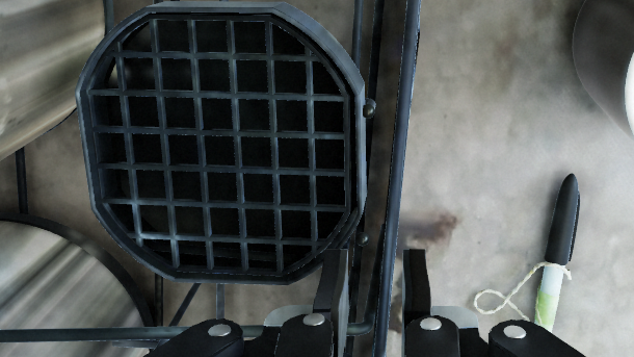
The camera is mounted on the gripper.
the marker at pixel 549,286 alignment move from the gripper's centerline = Right by 89 mm, down by 89 mm
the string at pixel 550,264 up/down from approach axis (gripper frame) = Down by 74 mm
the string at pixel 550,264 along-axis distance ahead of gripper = 149 mm
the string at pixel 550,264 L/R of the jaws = Right
